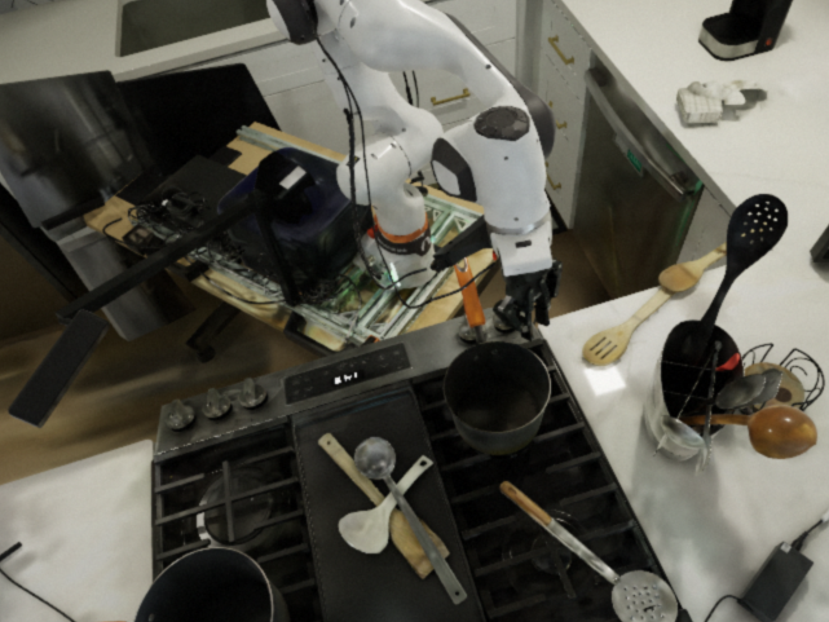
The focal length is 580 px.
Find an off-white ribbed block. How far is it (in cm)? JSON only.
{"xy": [691, 114], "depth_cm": 136.4}
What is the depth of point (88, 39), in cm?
199.3
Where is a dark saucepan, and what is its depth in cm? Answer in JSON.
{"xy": [480, 380], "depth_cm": 104.9}
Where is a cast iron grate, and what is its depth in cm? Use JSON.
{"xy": [485, 595], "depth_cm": 88.3}
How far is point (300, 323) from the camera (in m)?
1.425
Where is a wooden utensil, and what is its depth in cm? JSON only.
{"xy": [671, 278], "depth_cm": 114.5}
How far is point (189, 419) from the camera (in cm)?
111.3
